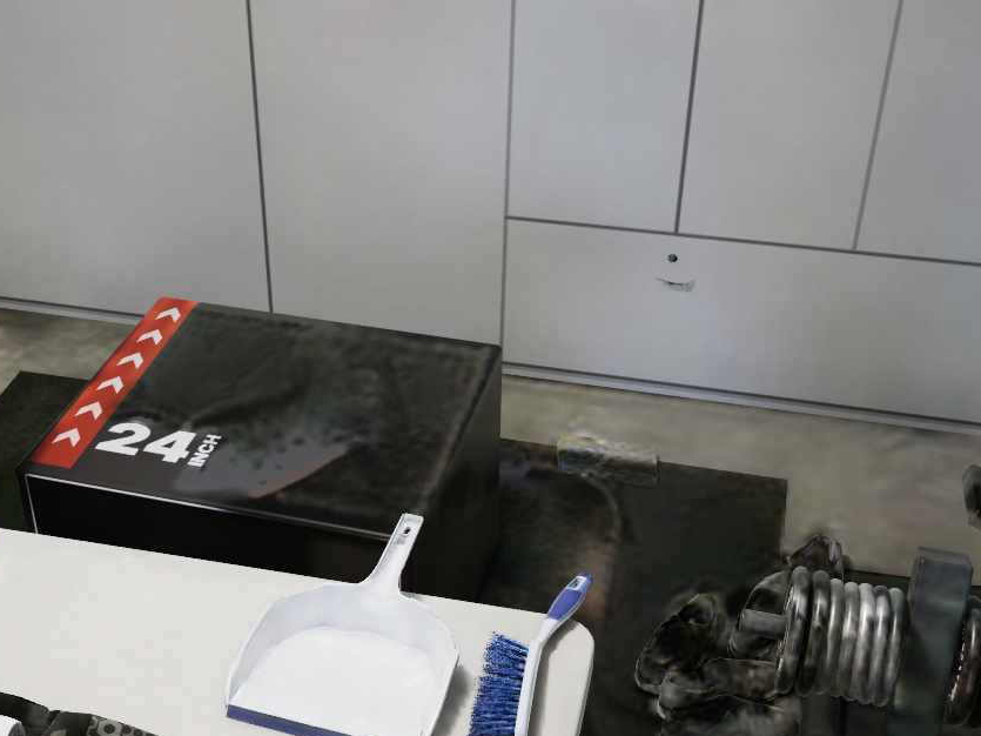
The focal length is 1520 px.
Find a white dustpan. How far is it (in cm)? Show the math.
Location: (308, 668)
Endpoints: (270, 603), (459, 653)
Apparent span = sqrt((459 - 270)**2 + (653 - 603)**2) = 196 px
Real span ~ 23.6 cm
Depth = focal length * real span / apparent span = 1520 * 23.6 / 196 = 183.0 cm
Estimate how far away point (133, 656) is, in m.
1.80
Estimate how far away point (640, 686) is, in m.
2.92
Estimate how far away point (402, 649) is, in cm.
179.7
